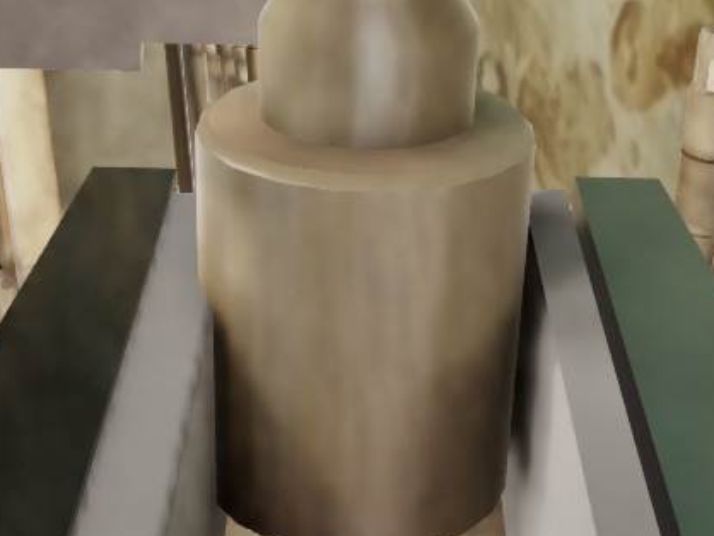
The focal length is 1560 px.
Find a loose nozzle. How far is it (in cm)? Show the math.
Pixel: (340, 304)
Edge pixels: (195, 157), (534, 157)
Span in pixels = 534 - 195 = 339 px
Real span: about 1.3 cm
Distance from the camera = focal length * real span / span in pixels = 1560 * 1.3 / 339 = 6.0 cm
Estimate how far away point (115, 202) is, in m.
0.072
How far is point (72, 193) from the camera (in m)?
1.167
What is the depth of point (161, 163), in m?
1.190
